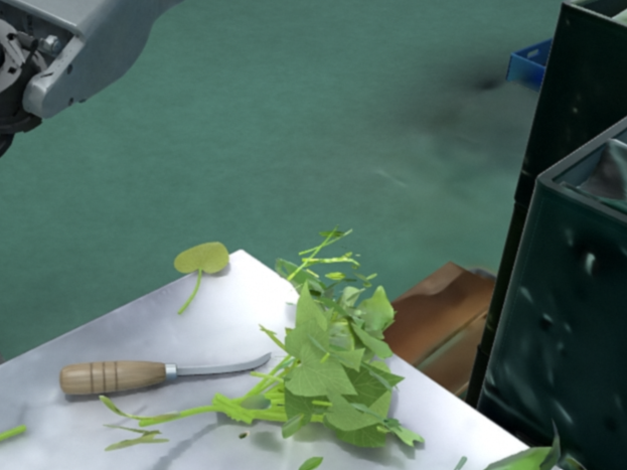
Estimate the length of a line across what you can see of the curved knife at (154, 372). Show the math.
True span ≈ 17.5 cm
Opposite edges: (59, 380), (261, 365)
Apparent span = √((261 − 59)² + (380 − 365)²) = 203 px
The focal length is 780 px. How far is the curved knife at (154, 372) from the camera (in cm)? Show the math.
Distance from the camera = focal length × true span ÷ apparent span = 780 × 17.5 ÷ 203 = 67.2 cm
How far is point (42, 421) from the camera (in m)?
0.662
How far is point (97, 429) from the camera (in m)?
0.663
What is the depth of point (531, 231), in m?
0.632
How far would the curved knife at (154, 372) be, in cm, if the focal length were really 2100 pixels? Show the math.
Distance from the camera = focal length × true span ÷ apparent span = 2100 × 17.5 ÷ 203 = 181.0 cm
